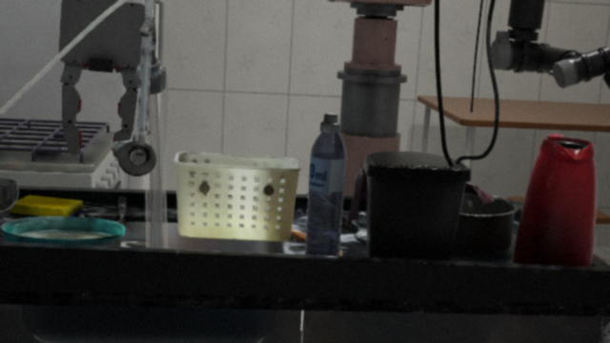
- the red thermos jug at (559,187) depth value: 1.24 m.
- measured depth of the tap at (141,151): 1.11 m.
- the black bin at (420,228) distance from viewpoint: 1.22 m.
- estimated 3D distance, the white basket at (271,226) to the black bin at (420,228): 0.22 m.
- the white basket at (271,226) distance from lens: 1.15 m.
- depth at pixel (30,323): 1.30 m.
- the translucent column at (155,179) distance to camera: 1.35 m.
